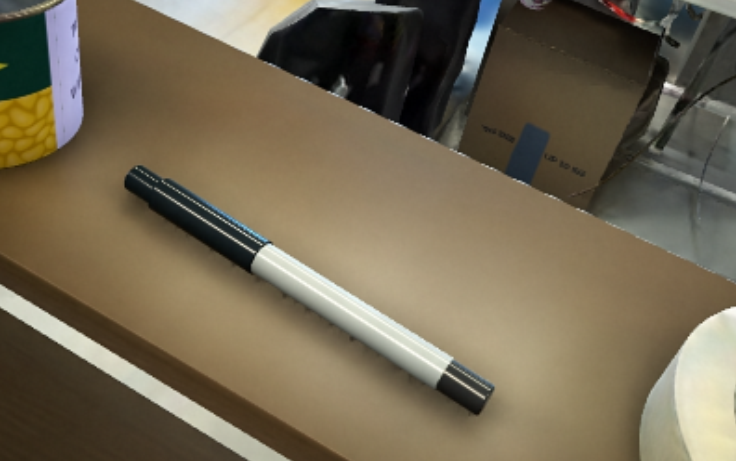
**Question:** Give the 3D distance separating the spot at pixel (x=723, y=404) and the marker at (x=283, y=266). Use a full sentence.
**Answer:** As the crow flies, the spot at pixel (x=723, y=404) to the marker at (x=283, y=266) is 13.0 cm.

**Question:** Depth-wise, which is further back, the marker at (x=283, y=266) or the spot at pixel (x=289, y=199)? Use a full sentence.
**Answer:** Comparing how far the marker at (x=283, y=266) and the spot at pixel (x=289, y=199) are from the camera, the farther is the spot at pixel (x=289, y=199).

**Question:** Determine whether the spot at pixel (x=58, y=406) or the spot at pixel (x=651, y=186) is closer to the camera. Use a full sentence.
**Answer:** In the comparison between the spot at pixel (x=58, y=406) and the spot at pixel (x=651, y=186), the closer to the camera is the spot at pixel (x=58, y=406).

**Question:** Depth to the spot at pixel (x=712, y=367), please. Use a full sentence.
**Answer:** The spot at pixel (x=712, y=367) sits 22.3 cm from the camera.

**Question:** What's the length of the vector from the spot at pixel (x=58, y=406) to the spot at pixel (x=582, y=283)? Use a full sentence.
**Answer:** A straight line from the spot at pixel (x=58, y=406) to the spot at pixel (x=582, y=283) would be 23.0 cm long.

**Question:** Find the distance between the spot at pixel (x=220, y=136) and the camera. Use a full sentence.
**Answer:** The camera sees the spot at pixel (x=220, y=136) at a depth of 29.9 cm.

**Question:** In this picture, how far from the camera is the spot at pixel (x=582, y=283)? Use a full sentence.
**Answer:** The range from the camera to the spot at pixel (x=582, y=283) is 27.6 cm.

